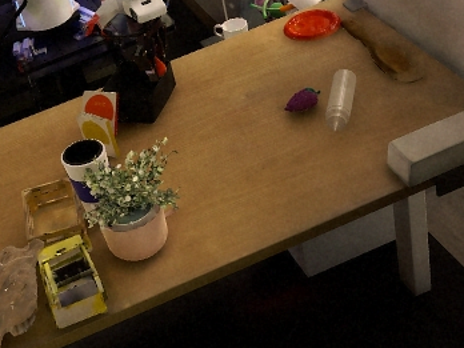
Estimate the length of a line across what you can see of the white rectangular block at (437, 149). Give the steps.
Physical size ≈ 13.5 cm
Endpoints: (427, 125), (454, 190)
Apparent size = √((454 - 427)² + (190 - 125)²) = 70 px
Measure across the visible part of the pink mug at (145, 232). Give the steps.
Physical size ≈ 11.6 cm
Endpoints: (109, 248), (166, 224)
Apparent size = √((166 - 109)² + (248 - 224)²) = 62 px
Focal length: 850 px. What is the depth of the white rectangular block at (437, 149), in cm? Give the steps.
Depth = focal length · physical size / apparent size = 850 · 13.5 / 70 = 163.9 cm
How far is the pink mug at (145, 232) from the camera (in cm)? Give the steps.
Depth = focal length · physical size / apparent size = 850 · 11.6 / 62 = 159.0 cm
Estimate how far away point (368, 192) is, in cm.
160.9
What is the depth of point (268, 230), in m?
1.592
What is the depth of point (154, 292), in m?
1.532
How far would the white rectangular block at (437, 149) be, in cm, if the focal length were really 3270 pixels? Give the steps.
Depth = focal length · physical size / apparent size = 3270 · 13.5 / 70 = 630.6 cm
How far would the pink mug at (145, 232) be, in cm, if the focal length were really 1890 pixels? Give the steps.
Depth = focal length · physical size / apparent size = 1890 · 11.6 / 62 = 353.6 cm
